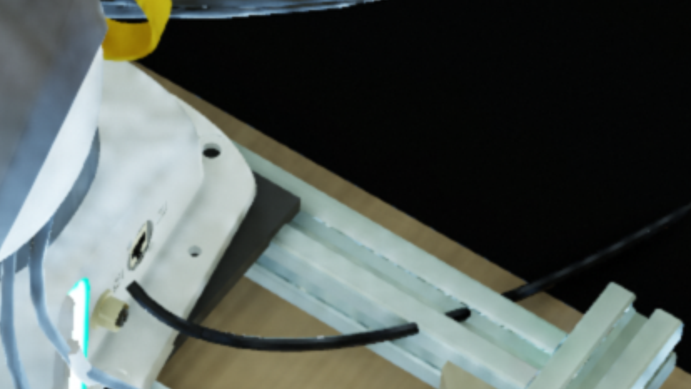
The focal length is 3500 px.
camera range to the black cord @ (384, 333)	151 cm
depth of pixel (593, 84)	165 cm
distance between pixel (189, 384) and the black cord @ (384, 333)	9 cm
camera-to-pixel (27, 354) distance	142 cm
